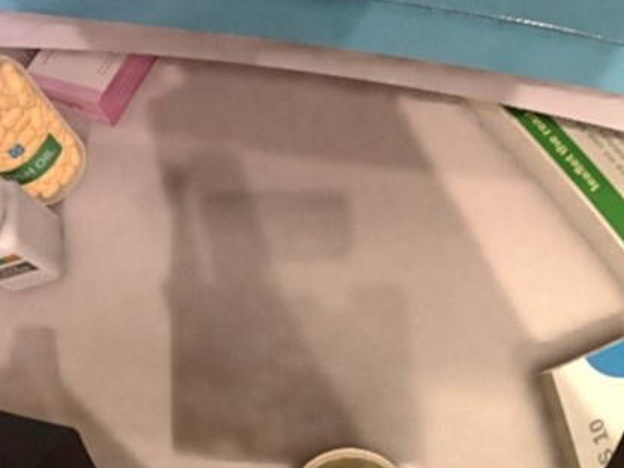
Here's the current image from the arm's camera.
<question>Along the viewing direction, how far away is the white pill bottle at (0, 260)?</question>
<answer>17.9 cm</answer>
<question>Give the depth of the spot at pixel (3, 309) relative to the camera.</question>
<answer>21.0 cm</answer>
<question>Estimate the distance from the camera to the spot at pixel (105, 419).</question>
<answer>19.1 cm</answer>
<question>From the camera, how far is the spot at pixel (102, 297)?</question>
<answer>21.1 cm</answer>
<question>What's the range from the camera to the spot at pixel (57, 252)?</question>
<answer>21.2 cm</answer>
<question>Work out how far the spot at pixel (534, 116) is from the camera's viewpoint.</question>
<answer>20.8 cm</answer>
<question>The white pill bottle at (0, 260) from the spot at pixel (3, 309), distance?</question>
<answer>4.7 cm</answer>
